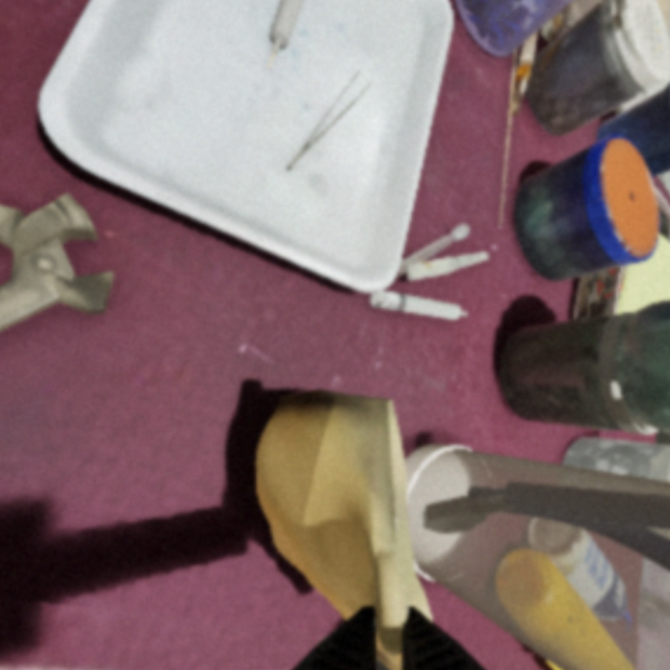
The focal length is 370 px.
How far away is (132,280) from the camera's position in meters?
0.227

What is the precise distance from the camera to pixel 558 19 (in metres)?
0.429

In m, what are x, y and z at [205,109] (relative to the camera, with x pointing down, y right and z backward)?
(-0.140, -0.076, -0.249)

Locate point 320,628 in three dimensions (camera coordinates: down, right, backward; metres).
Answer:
(0.198, -0.006, -0.248)

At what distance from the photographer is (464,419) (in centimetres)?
32.2

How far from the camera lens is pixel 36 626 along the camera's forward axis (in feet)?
0.639

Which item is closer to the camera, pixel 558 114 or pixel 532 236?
pixel 532 236

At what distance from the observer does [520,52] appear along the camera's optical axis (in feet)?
1.376

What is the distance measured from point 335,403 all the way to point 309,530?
0.054m

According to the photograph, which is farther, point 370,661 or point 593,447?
point 593,447

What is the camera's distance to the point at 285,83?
27.5 centimetres

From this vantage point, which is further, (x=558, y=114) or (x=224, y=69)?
(x=558, y=114)

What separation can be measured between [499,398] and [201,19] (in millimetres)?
372

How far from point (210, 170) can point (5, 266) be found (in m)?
0.114

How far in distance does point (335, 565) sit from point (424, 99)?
0.347 m

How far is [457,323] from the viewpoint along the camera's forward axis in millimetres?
330

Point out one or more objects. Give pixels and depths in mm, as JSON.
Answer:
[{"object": "yellow cloth", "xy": [349, 494], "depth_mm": 142}, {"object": "tall translucent container", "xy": [551, 581], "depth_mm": 149}, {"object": "white tray", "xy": [123, 71], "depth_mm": 230}]

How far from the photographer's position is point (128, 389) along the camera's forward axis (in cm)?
22.0
